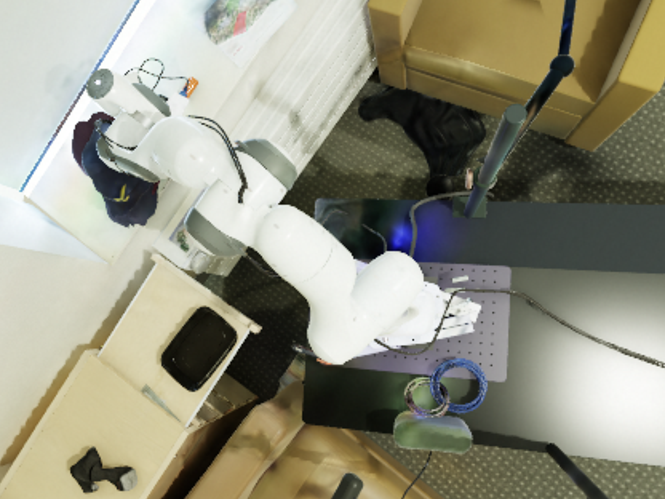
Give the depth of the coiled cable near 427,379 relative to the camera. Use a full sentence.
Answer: Along the camera's viewing axis, the coiled cable near 427,379 is 5.0 ft out.
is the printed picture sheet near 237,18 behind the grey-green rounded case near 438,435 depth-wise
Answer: Yes
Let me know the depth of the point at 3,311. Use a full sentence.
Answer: The point at 3,311 sits 4.4 ft from the camera.
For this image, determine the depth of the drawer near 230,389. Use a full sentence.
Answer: By my estimate, the drawer near 230,389 is 7.0 ft from the camera.
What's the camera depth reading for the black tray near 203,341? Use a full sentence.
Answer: Along the camera's viewing axis, the black tray near 203,341 is 5.4 ft out.
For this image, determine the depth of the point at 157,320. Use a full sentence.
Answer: The photo places the point at 157,320 at a depth of 5.5 ft.
